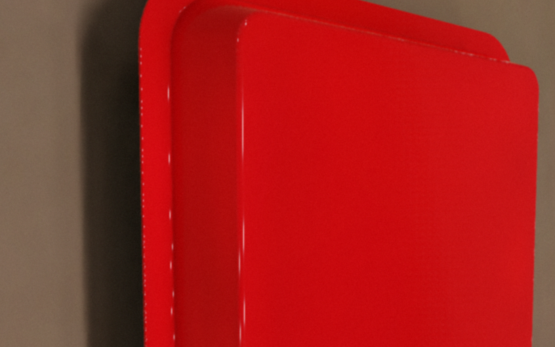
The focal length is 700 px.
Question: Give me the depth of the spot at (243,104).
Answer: Roughly 26.4 centimeters from the viewpoint.

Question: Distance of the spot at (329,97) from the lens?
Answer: It's roughly 29.2 centimeters from the lens.

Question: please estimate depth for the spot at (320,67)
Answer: Its depth is about 28.9 centimeters.

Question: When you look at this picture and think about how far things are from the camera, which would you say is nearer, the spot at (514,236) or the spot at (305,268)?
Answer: The spot at (305,268).

